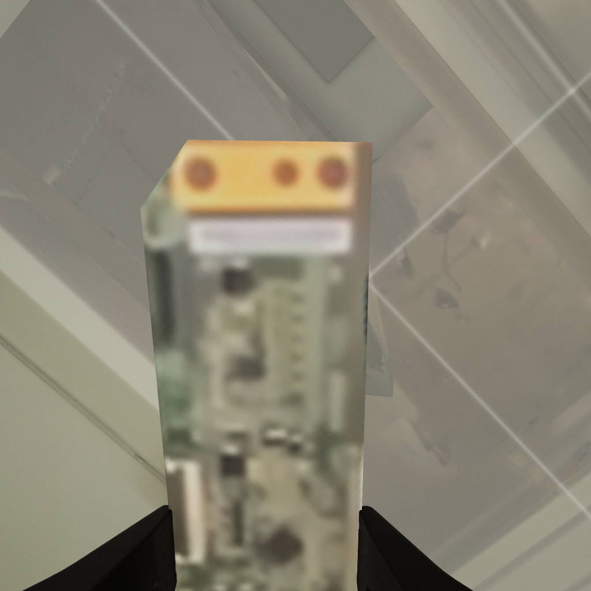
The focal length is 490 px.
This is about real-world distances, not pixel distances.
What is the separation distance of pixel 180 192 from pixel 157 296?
1.8 cm

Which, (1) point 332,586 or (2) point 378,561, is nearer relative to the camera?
(2) point 378,561

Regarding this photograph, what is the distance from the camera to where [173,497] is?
0.309 feet

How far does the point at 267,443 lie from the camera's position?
0.091 m

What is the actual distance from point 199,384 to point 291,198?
0.037 meters

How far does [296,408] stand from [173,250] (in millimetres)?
36

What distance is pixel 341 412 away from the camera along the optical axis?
0.295 ft

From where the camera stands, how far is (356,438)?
9.1 centimetres

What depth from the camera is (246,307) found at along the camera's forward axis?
0.279 feet

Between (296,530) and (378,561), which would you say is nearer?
(378,561)

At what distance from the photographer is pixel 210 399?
8.9 centimetres

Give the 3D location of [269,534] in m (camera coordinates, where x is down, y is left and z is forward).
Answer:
(0.047, 0.005, 0.096)

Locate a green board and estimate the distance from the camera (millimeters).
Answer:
[294,255], 83 millimeters

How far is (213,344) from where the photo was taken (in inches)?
3.41

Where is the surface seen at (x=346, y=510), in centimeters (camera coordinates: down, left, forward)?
(4.2, -1.0, 9.5)

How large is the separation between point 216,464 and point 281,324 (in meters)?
0.031

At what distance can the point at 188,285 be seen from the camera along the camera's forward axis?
0.276ft
